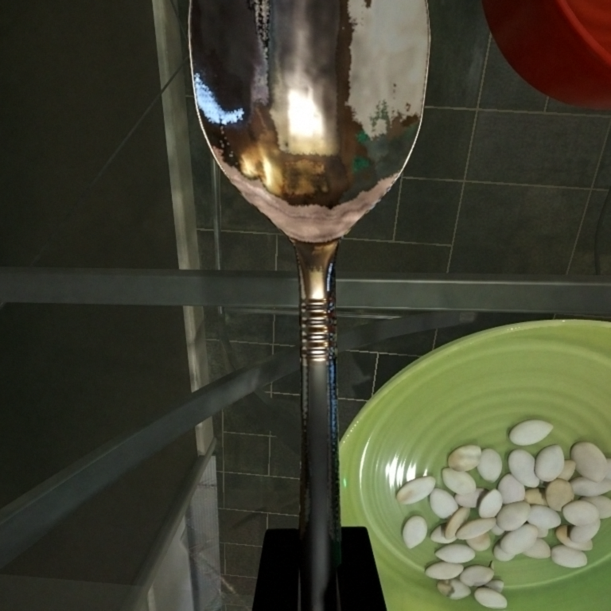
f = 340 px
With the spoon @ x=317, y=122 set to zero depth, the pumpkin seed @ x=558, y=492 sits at 9 centimetres.
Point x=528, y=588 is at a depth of 19 centimetres.
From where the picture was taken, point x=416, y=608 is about 19 centimetres away.
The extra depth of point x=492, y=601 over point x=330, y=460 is 13 centimetres.
